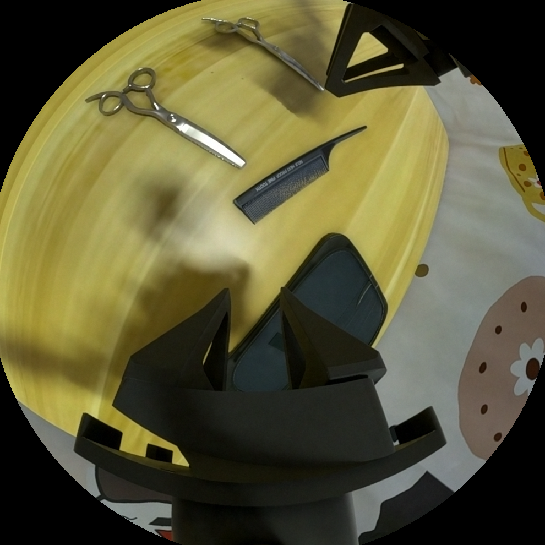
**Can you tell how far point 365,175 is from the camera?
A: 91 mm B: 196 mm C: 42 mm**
B

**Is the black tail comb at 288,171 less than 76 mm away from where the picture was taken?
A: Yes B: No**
B

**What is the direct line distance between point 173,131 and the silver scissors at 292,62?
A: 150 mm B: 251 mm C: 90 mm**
A

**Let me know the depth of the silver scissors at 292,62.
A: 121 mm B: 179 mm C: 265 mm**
A

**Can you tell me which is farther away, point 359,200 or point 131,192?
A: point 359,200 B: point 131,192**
A

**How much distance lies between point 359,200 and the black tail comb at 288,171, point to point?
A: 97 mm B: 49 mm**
A

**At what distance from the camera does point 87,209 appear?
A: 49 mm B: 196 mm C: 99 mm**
C

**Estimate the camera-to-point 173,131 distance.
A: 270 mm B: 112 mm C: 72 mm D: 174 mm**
B

